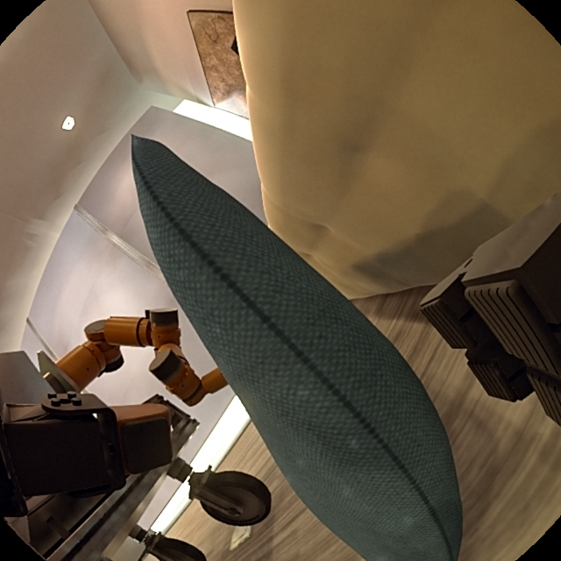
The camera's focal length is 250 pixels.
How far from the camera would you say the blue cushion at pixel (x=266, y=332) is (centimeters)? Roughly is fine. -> 10 cm.
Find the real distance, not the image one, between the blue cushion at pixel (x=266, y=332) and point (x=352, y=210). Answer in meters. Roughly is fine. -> 0.22 m.
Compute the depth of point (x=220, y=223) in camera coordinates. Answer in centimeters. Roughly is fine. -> 11 cm.
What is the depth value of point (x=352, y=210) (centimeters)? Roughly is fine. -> 27 cm.
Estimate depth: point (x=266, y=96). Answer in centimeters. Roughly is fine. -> 17 cm.
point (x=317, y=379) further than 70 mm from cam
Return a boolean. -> True
